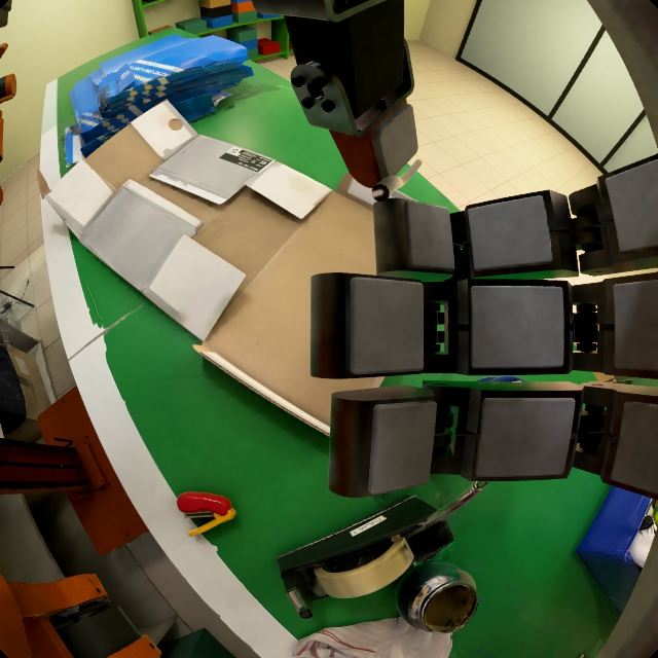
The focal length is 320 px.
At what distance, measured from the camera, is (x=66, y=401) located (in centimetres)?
86.9

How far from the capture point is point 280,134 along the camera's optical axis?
52.1 centimetres

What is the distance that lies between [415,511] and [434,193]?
484 millimetres

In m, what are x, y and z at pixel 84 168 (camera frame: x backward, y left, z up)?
(-0.383, 0.423, 0.279)

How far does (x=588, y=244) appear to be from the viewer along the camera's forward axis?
0.088 m

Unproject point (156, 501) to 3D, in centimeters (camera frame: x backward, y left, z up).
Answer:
(-28.6, 19.5, -19.5)

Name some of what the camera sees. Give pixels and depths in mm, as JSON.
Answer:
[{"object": "round footed cup", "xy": [428, 598], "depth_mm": 209}, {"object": "long black container", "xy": [291, 570], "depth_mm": 237}, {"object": "flat blue box", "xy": [184, 105], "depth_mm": 482}, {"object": "thin rod", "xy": [460, 501], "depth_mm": 211}]

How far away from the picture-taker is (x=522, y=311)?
3.41 inches

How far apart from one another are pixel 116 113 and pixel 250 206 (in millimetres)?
389

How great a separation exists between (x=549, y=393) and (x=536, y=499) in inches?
15.12

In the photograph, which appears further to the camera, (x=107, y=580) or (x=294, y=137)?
(x=107, y=580)

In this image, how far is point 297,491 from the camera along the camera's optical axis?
12.24 inches

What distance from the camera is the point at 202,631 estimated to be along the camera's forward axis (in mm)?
804

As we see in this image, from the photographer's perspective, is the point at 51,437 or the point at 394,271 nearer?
the point at 394,271

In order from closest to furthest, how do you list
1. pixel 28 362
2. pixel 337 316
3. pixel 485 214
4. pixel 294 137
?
pixel 337 316 < pixel 485 214 < pixel 294 137 < pixel 28 362

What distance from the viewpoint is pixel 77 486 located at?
0.677 meters

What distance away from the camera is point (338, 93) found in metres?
0.069

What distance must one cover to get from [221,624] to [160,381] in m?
1.336
